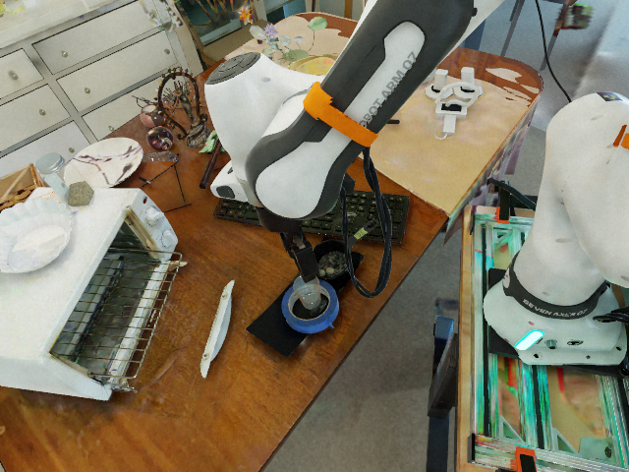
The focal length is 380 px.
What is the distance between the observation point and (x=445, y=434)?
3.830ft

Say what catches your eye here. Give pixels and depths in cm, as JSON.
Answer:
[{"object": "clear cup", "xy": [309, 297], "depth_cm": 69.5}, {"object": "blue tape roll", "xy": [313, 324], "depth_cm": 68.5}, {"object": "white fluted dish", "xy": [31, 230], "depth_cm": 68.7}, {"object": "dark metal ornament", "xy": [197, 133], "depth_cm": 108.2}]

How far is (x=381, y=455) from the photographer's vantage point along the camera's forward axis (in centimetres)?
125.3

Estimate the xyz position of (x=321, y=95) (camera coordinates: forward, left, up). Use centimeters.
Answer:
(29.3, -0.6, 10.9)

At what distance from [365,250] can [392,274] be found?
0.083 meters

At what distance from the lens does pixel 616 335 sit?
1.928ft

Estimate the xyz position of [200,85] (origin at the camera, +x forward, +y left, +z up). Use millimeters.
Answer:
(1307, 392, 521)

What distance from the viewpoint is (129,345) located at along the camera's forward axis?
0.714 m

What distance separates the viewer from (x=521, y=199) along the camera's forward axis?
0.791 m

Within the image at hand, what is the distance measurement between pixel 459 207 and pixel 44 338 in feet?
2.726

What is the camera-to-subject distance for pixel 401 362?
4.678ft

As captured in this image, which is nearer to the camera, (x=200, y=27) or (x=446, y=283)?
(x=446, y=283)

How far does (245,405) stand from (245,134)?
0.473 m

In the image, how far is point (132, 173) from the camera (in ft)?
3.503

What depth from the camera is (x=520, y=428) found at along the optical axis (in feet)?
2.019

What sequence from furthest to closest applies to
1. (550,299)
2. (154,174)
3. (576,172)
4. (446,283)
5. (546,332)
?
(446,283) → (154,174) → (546,332) → (550,299) → (576,172)

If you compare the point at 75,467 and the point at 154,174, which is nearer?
the point at 75,467

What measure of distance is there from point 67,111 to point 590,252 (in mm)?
2323
